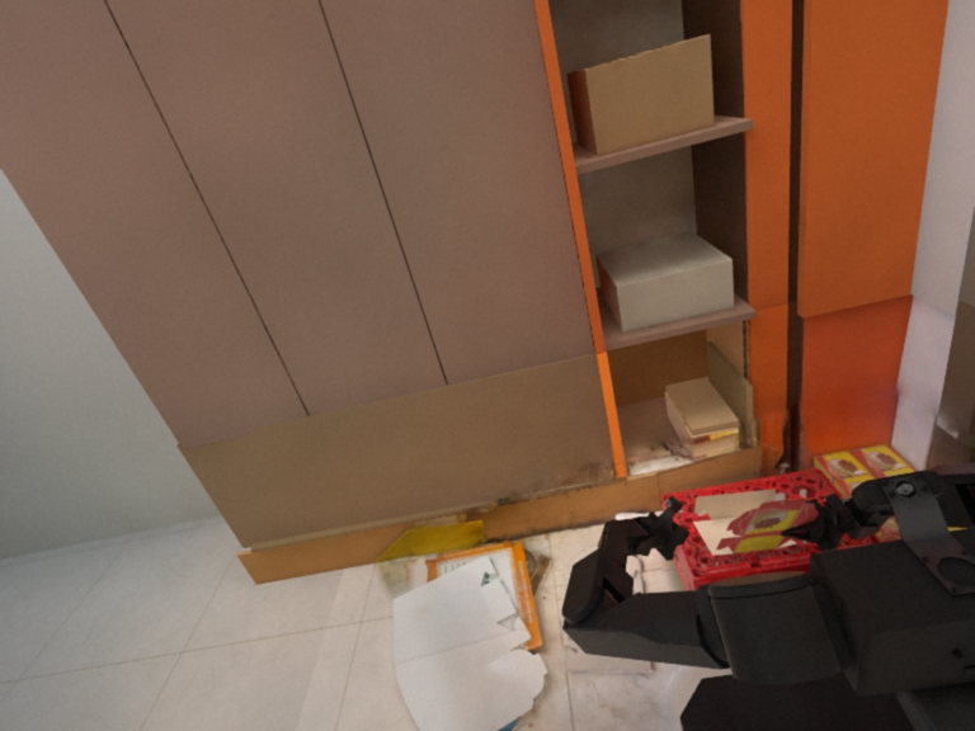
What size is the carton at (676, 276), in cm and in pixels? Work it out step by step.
Actual size ≈ 38.8 cm
Opposite edges: (602, 293), (732, 264)
Size in pixels = √((732 − 602)² + (293 − 264)²) = 133 px
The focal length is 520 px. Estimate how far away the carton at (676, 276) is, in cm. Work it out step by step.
Distance = focal length × actual size ÷ size in pixels = 520 × 38.8 ÷ 133 = 151.7 cm
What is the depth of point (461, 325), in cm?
142.2
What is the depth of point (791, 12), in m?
1.121
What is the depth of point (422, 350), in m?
1.458
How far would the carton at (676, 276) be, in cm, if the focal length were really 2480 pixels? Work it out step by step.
Distance = focal length × actual size ÷ size in pixels = 2480 × 38.8 ÷ 133 = 723.5 cm
